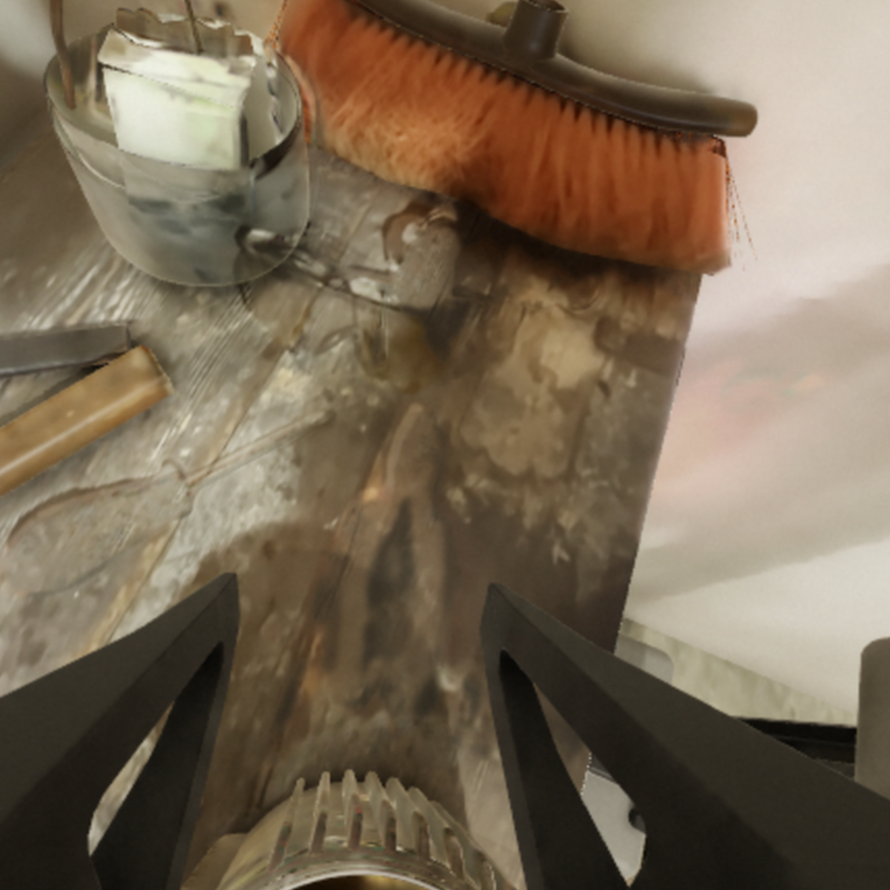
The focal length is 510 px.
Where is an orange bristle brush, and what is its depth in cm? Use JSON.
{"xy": [432, 67], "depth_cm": 35.2}
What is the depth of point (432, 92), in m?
0.358
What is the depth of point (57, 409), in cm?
31.0
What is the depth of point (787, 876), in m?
0.040
